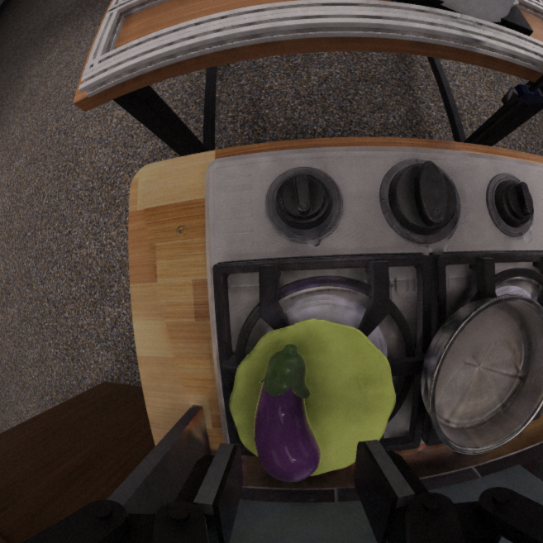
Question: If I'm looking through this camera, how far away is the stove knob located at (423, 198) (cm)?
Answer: Approximately 14.5 cm.

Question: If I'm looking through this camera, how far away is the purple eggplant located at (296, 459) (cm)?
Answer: Approximately 11.8 cm.

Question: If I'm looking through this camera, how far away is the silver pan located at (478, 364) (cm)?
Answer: Approximately 14.0 cm.

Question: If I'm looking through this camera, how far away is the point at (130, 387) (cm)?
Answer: Approximately 77.2 cm.

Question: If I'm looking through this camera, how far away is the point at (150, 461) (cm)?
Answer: Approximately 12.5 cm.

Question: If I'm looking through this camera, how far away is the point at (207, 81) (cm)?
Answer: Approximately 59.8 cm.

